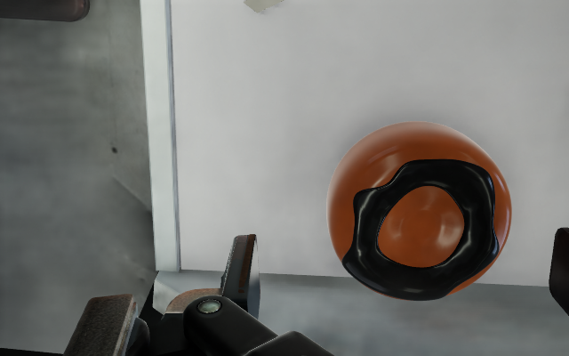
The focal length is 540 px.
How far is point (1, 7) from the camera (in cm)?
94.1
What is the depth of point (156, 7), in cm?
17.2
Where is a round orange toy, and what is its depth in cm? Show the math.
Position in the image: (433, 238)
Edge pixels: (326, 210), (511, 210)
Span in the image = 511 - 326 = 185 px
Actual span ≈ 5.8 cm
Depth = focal length × actual span / span in the image = 540 × 5.8 / 185 = 16.9 cm
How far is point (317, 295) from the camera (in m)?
0.206
